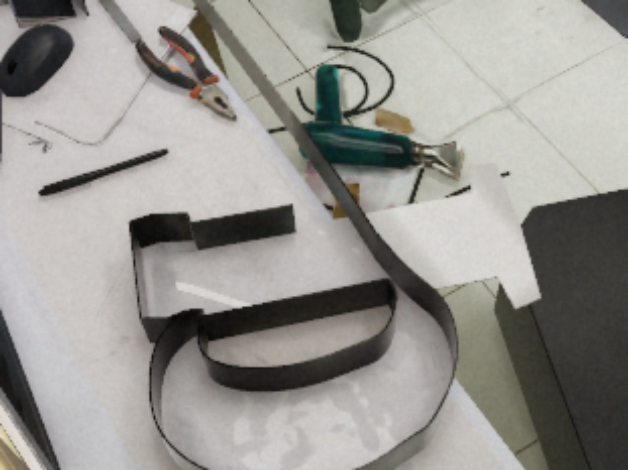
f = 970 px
- Depth reading at the dark grey curved strip seen at <261, 354>? Use a full sentence.
- Along the camera's viewing axis, the dark grey curved strip seen at <261, 354> is 35.6 inches out.
- So how far away from us is the surface at <249, 259> in this picture? Use a full sentence.
- The surface at <249, 259> lies at roughly 37.8 inches from the camera.
- In this picture, how far from the camera is the black mouse seen at <39, 47>? Use a full sentence.
- Seen from the camera, the black mouse seen at <39, 47> lies at a depth of 43.1 inches.
- depth of the surface at <67, 17>
Use a full sentence.
- The distance from the camera to the surface at <67, 17> is 45.6 inches.
- Tell me how far into the scene the surface at <326, 134> sits, measured from the camera. Use a full sentence.
- The camera is separated from the surface at <326, 134> by 73.8 inches.
- What's the z-distance of the surface at <427, 436> from the camera? Use a full sentence.
- The z-distance from the camera to the surface at <427, 436> is 32.5 inches.
